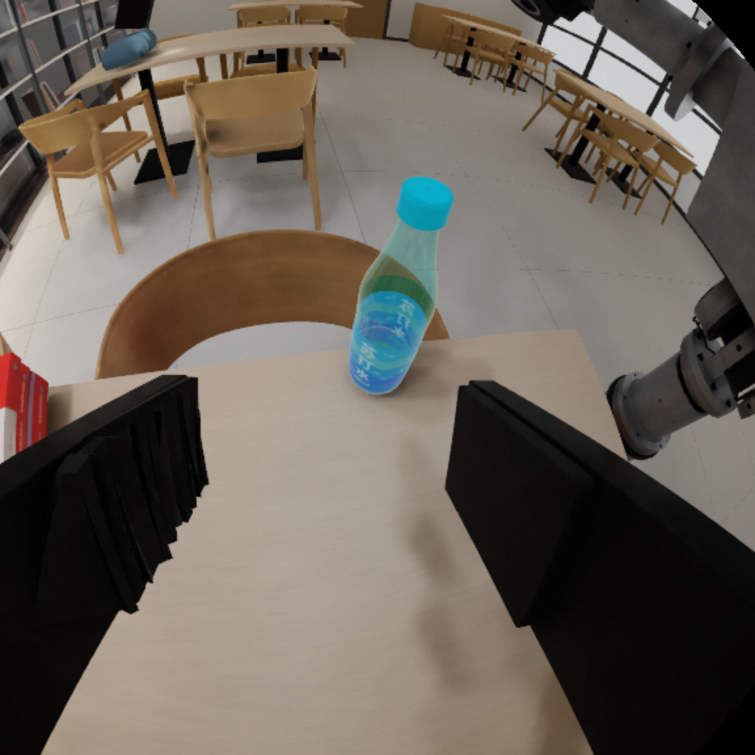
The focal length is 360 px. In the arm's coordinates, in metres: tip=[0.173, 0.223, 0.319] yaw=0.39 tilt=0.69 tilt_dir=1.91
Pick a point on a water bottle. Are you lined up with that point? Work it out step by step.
Water bottle: at (396, 294)
Spot straight below the gripper: (315, 514)
Gap right in the image ≈ 0.047 m
Gap up in the image ≈ 0.125 m
Image right, in the arm's axes = (cos(yaw), sin(yaw)) = (cos(0.39), sin(0.39)) = (0.925, 0.380)
Image up, in the arm's axes = (-sin(yaw), cos(yaw)) = (-0.380, 0.925)
Move = gap right * image right + gap up * image up = 0.047 * (0.925, 0.380) + 0.125 * (-0.380, 0.925) = (-0.004, 0.133) m
Goal = tip + move = (0.173, 0.223) + (-0.004, 0.133) = (0.169, 0.356) m
Distance to move = sqrt((-0.004)^2 + 0.133^2) = 0.133 m
Lined up (within 0.02 m)? 0.133 >= 0.02, so no
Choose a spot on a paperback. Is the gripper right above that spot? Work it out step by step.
Paperback: at (22, 399)
Spot straight below the gripper: (315, 514)
Gap right in the image ≈ -0.311 m
Gap up in the image ≈ 0.070 m
Image right, in the arm's axes = (cos(yaw), sin(yaw)) = (cos(0.39), sin(0.39)) = (0.925, 0.380)
Image up, in the arm's axes = (-sin(yaw), cos(yaw)) = (-0.380, 0.925)
Move = gap right * image right + gap up * image up = -0.311 * (0.925, 0.380) + 0.070 * (-0.380, 0.925) = (-0.314, -0.053) m
Goal = tip + move = (0.173, 0.223) + (-0.314, -0.053) = (-0.141, 0.170) m
Distance to move = sqrt((-0.314)^2 + (-0.053)^2) = 0.318 m
Lined up (within 0.02 m)? 0.318 >= 0.02, so no
